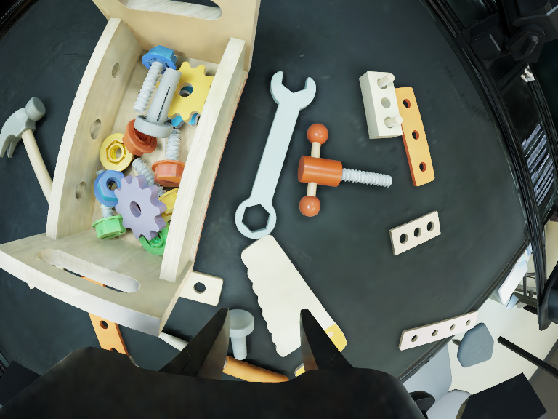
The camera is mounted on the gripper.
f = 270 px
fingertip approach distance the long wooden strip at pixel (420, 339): 4.2 inches
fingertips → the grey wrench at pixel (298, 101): 7.5 inches
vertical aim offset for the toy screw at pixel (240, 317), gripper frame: 3.5 inches down
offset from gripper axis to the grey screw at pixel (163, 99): 3.3 inches to the left; 4.3 inches up
